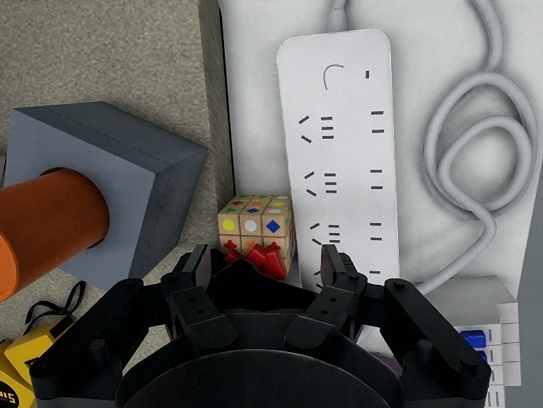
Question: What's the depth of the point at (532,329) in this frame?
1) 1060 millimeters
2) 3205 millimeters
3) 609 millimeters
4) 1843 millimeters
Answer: 1

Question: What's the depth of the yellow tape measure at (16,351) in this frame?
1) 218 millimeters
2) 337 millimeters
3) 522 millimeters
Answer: 2

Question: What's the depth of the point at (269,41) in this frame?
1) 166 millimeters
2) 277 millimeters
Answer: 2

